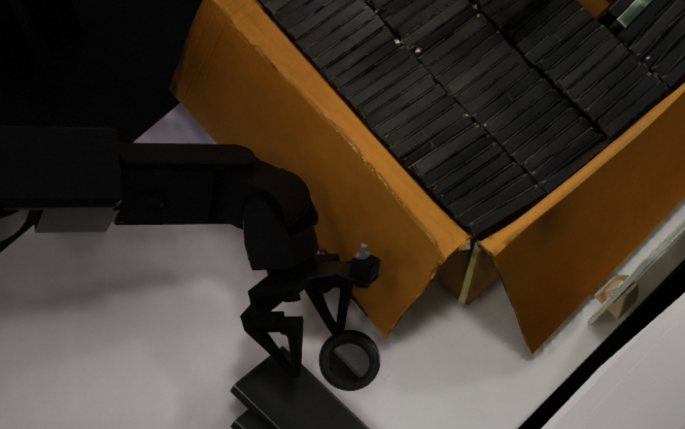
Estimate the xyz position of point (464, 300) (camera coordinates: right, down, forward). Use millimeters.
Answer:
(147, 104, 1432)

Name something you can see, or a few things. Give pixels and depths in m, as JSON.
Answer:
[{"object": "glass divider", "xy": [623, 299], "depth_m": 1.399}, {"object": "standing black box", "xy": [648, 58], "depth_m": 1.330}, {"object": "black cable hole cover", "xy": [330, 343], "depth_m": 1.426}]

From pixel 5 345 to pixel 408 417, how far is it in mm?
488

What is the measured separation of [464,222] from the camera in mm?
1269

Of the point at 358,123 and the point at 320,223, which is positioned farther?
the point at 320,223

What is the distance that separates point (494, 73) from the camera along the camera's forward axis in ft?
4.346

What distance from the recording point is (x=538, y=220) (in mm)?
1277

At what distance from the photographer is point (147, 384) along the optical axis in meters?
1.408

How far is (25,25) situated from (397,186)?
1.024 meters

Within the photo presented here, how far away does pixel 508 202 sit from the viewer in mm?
1277

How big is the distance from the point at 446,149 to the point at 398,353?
276 mm

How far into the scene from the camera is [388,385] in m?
1.414

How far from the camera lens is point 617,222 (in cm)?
137.9

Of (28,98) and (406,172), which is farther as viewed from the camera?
(28,98)

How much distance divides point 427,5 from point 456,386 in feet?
1.473

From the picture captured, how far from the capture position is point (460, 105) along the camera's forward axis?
4.314 feet

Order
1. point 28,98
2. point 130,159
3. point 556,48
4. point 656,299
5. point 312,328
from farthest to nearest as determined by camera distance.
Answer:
point 28,98, point 656,299, point 312,328, point 556,48, point 130,159

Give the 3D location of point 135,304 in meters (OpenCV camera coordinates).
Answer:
(-0.251, 0.109, 1.437)
